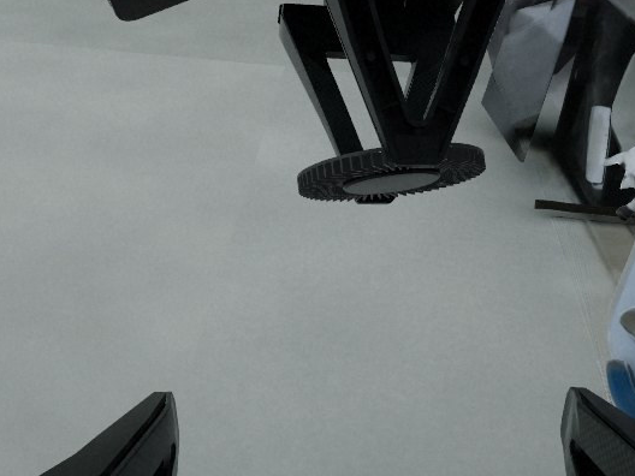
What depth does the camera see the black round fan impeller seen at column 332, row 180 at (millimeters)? 200
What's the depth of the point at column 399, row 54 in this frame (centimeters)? 25.2
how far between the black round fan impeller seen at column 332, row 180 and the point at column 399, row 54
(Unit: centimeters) 7.8
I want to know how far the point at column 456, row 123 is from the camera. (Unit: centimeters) 18.3
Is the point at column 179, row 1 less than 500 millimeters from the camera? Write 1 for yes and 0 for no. 1
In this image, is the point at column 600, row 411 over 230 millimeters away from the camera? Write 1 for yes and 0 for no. 0
